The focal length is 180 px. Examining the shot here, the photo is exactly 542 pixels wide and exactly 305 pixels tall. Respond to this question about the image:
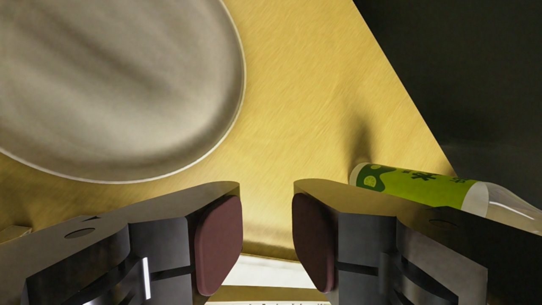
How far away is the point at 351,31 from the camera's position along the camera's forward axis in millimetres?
287

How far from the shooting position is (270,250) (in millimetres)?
270

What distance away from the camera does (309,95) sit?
0.880 ft

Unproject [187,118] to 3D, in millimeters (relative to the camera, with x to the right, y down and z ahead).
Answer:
(-94, -38, 205)

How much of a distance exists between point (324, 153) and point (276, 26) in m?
0.191

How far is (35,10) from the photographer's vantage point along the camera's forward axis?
152 millimetres

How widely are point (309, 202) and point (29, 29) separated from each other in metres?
0.261

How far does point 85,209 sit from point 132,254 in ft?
0.647

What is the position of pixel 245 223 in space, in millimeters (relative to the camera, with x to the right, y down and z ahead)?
(-35, 97, 249)

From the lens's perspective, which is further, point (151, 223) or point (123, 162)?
point (123, 162)

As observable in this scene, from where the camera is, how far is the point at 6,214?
0.523 ft

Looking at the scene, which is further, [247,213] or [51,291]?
[247,213]

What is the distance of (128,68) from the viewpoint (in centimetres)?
17.9

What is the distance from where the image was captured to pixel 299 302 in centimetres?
19.2

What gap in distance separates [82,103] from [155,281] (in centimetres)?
20.1

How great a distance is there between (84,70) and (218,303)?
0.241m

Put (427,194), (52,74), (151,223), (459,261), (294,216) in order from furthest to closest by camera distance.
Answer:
(427,194) → (52,74) → (294,216) → (151,223) → (459,261)

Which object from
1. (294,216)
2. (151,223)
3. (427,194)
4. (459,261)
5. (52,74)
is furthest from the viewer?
(427,194)

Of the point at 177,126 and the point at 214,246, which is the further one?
the point at 177,126

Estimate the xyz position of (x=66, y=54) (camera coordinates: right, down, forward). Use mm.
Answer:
(-181, -87, 161)

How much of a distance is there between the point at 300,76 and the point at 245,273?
11.02 inches

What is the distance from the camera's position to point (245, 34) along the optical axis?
0.733 feet

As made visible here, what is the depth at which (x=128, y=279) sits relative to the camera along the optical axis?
0.045 meters
